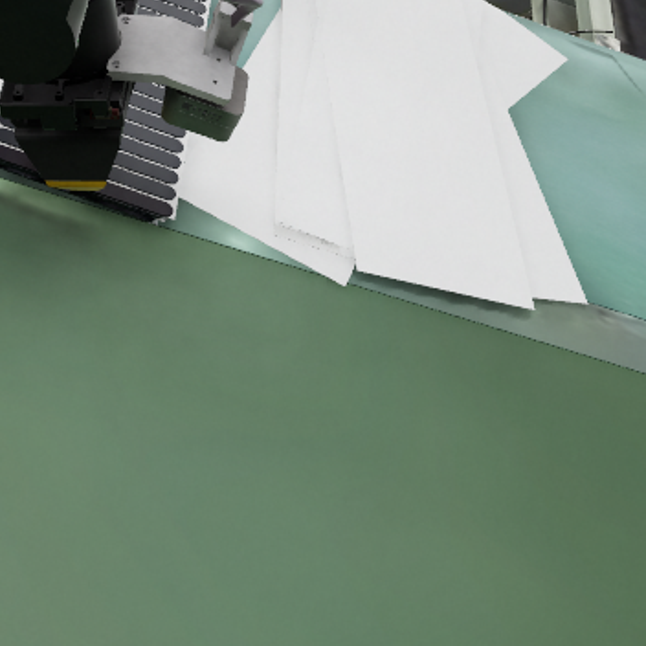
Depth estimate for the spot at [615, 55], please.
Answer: about 5.0 ft
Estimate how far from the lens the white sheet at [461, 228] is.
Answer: about 4.2 ft
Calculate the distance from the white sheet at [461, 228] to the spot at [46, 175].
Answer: about 1.0 ft
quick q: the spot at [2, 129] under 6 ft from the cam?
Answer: yep
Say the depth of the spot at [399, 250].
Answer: about 4.1 ft
